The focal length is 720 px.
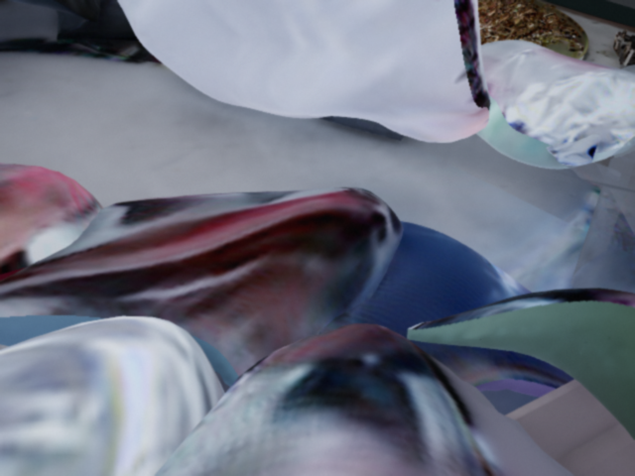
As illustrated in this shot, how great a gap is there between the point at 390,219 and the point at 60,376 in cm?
23.0

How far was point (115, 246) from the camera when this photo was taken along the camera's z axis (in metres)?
0.380

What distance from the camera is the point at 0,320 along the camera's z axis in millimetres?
316

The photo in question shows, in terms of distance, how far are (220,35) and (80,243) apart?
1.028 feet

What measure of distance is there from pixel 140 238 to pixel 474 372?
0.188 metres

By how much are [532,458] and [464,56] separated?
32.1 centimetres

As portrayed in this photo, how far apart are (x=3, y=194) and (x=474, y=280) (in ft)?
0.864

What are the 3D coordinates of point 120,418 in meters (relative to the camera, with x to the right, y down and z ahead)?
(-0.067, 0.061, 0.245)

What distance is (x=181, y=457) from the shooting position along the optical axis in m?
0.230

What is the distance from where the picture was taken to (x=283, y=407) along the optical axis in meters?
0.240

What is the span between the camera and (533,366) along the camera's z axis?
1.239 feet

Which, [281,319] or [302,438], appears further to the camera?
[281,319]

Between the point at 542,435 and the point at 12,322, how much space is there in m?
0.234

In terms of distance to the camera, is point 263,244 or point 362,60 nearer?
point 263,244

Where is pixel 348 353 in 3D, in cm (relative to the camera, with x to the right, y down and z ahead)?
(1.2, 4.3, 27.1)

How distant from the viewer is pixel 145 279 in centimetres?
35.1

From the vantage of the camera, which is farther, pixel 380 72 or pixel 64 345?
pixel 380 72

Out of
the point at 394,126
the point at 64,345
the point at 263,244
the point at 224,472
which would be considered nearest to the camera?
the point at 224,472

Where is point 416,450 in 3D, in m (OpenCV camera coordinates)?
(0.031, 0.066, 0.224)

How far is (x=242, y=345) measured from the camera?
326 mm

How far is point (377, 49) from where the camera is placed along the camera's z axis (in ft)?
1.715

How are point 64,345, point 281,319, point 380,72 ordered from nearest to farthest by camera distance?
point 64,345, point 281,319, point 380,72

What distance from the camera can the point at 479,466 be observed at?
0.741ft
